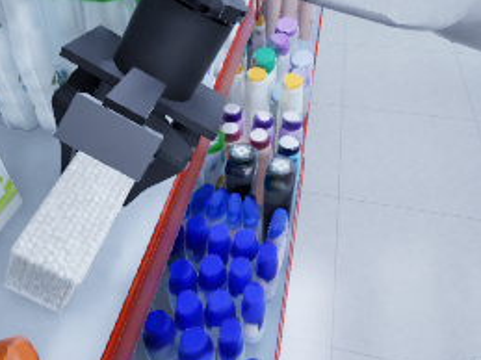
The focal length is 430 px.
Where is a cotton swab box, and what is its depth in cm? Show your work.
Position in the image: (78, 218)
Endpoints: (33, 214), (98, 248)
Apparent span = sqrt((98 - 33)^2 + (248 - 214)^2) = 73 px
Real span: about 4.5 cm
Depth = focal length * real span / apparent span = 430 * 4.5 / 73 = 26.5 cm
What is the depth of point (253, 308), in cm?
53.5
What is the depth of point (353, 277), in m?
1.47
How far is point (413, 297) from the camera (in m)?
1.41
